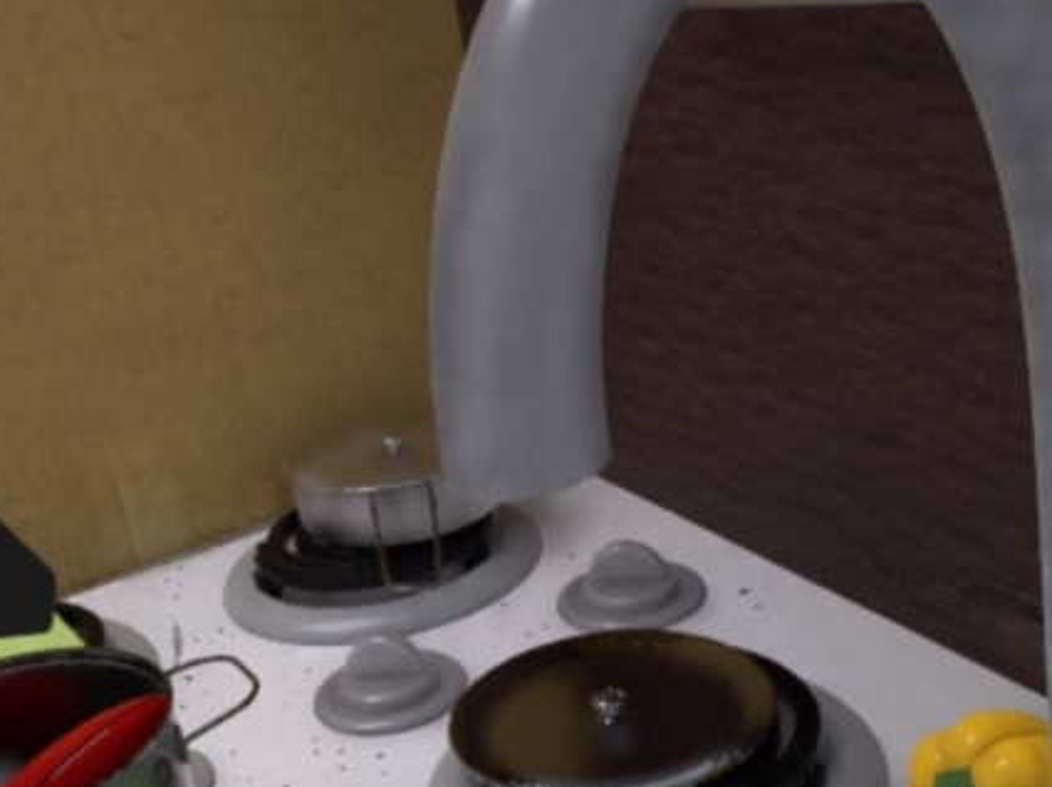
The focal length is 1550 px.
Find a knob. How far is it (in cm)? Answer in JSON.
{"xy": [384, 681], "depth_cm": 51.6}
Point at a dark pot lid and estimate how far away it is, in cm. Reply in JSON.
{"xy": [689, 711], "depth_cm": 43.5}
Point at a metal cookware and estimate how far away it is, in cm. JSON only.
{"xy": [392, 436], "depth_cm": 61.0}
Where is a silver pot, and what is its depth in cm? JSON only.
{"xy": [387, 525], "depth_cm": 58.0}
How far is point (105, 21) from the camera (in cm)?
60.9
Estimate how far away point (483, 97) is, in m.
0.163
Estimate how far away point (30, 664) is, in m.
0.406
